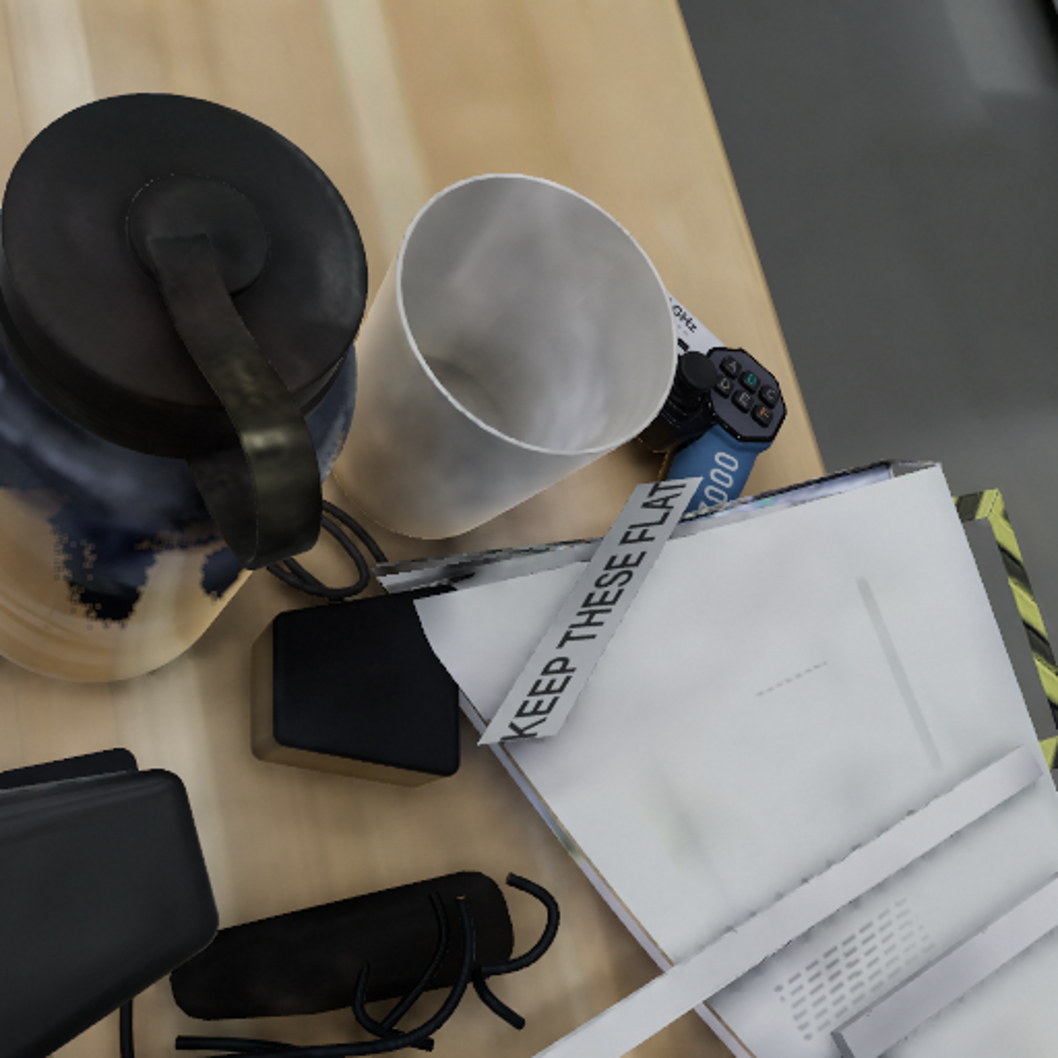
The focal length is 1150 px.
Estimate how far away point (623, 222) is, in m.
0.546
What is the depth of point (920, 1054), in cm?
40.0
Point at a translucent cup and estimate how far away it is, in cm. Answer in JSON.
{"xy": [527, 362], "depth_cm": 44.8}
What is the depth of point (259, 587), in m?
0.415
